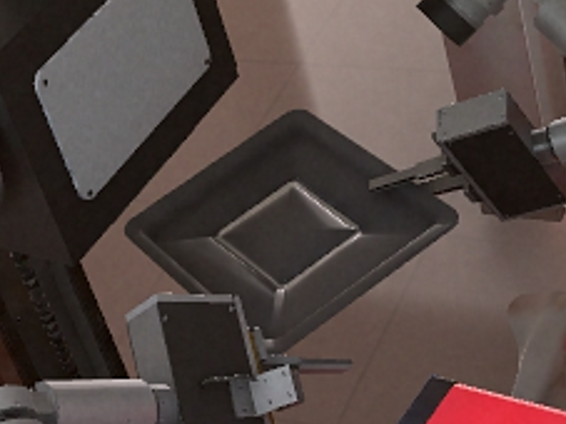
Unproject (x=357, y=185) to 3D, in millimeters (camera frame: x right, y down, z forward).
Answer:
(82, -29, 1779)

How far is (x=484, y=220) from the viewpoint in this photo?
3.07 meters

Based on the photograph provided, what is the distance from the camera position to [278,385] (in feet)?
3.77

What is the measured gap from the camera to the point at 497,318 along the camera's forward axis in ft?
9.41

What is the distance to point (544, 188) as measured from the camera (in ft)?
5.59

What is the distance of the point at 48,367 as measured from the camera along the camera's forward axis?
1.86 meters

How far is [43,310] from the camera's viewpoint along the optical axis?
178.7 cm

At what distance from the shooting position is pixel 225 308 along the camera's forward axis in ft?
3.88

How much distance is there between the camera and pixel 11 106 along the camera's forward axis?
1298 mm

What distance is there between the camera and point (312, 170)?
181.8 cm
